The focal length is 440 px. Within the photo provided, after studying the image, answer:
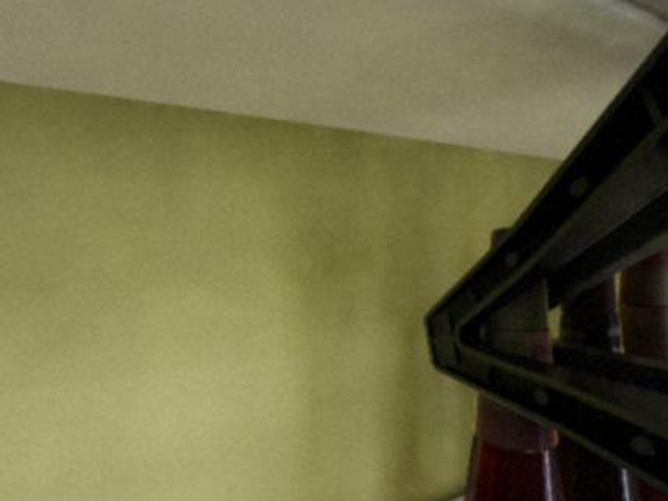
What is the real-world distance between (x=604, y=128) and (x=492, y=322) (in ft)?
0.149

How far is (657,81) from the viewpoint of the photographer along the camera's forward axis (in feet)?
0.209

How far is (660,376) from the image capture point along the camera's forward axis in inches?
3.34

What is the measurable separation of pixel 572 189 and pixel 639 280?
0.082 m

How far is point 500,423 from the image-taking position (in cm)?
9.4

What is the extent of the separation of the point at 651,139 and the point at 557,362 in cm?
5.6

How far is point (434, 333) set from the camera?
0.357ft

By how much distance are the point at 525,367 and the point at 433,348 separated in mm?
26

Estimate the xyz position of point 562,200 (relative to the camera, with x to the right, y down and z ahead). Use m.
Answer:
(0.039, -0.007, 0.082)

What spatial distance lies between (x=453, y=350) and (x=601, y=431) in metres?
0.034

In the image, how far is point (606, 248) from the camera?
9.5cm

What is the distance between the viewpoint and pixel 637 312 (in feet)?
0.444

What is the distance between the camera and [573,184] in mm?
74

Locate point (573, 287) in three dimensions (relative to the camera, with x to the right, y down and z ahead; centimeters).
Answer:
(5.1, 1.0, 10.1)

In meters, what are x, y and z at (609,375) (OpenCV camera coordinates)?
(0.055, 0.027, 0.091)

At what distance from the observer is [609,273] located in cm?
10.1

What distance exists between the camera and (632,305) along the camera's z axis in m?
0.137
